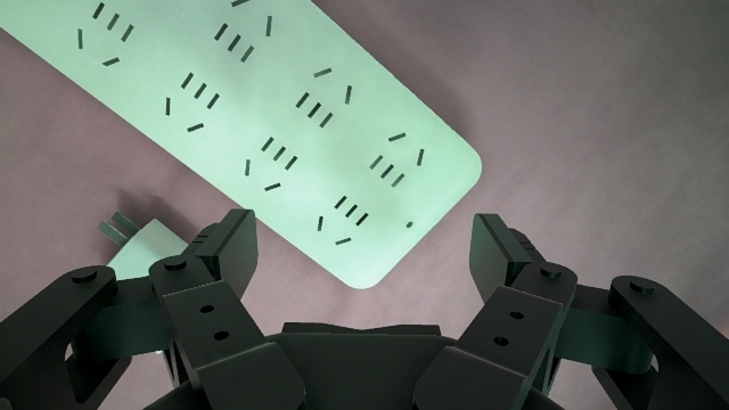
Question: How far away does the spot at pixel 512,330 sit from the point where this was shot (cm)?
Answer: approx. 7.6 centimeters

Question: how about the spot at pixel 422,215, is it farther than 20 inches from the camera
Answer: no

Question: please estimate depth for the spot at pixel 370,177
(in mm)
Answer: approx. 202 millimeters

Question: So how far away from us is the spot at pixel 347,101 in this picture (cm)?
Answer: approx. 19.1 centimeters

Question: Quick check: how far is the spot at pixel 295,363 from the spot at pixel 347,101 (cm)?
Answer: approx. 13.5 centimeters

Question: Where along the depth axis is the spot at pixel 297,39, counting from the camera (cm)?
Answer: approx. 18.2 centimeters

